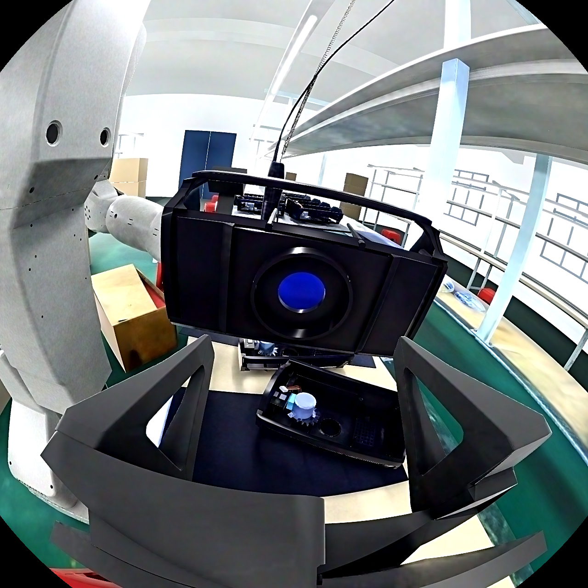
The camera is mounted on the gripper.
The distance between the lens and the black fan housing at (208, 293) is 16 centimeters.
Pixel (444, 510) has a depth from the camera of 5 centimeters.
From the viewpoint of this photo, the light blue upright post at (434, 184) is 36 centimeters away.
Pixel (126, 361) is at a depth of 111 centimeters.
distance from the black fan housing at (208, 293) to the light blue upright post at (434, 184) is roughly 41 centimeters
